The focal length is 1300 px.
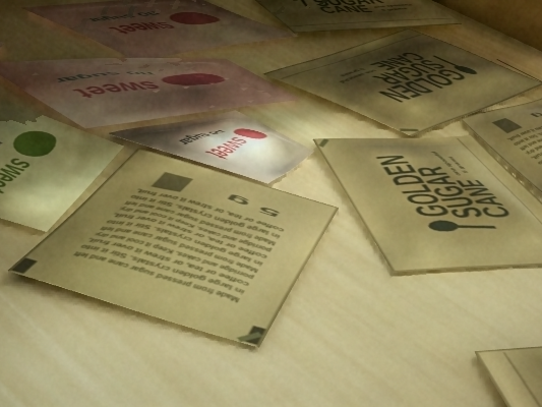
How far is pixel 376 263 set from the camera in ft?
0.940

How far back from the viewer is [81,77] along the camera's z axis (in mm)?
345

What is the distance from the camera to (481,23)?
42.6 cm

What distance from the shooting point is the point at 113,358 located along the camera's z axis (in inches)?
9.65

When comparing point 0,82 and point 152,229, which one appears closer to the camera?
point 152,229

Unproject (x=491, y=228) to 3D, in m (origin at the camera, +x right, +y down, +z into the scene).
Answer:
(0.051, 0.006, 0.300)

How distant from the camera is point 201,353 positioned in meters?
0.250

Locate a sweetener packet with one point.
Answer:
[149, 21]

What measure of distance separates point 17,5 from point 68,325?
0.167 meters

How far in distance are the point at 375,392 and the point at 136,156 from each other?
0.097 metres

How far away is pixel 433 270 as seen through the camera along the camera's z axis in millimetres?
287

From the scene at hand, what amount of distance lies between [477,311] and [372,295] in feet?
0.074

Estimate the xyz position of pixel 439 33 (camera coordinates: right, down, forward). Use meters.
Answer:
(0.054, -0.055, 0.414)

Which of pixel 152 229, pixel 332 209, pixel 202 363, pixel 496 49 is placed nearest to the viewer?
pixel 202 363

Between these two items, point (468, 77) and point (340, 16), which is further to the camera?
point (340, 16)

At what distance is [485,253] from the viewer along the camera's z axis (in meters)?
0.293

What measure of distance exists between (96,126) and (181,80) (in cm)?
3.6

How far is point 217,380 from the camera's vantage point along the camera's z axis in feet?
0.797
